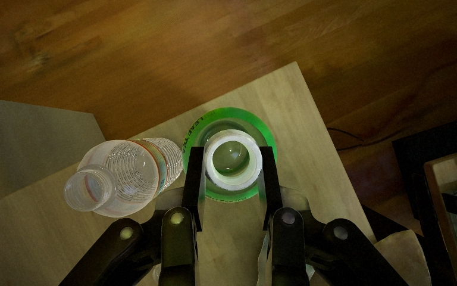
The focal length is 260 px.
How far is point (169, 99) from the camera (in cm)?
124.3
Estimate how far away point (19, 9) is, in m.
1.222
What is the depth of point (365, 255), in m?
0.090
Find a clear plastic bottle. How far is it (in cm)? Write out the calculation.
Position in the image: (137, 174)
Edge pixels: (120, 140), (125, 215)
Span in pixels = √((125 − 120)² + (215 − 140)²) = 75 px
True span ≈ 6.0 cm
Distance from the camera = focal length × true span ÷ span in pixels = 260 × 6.0 ÷ 75 = 20.8 cm
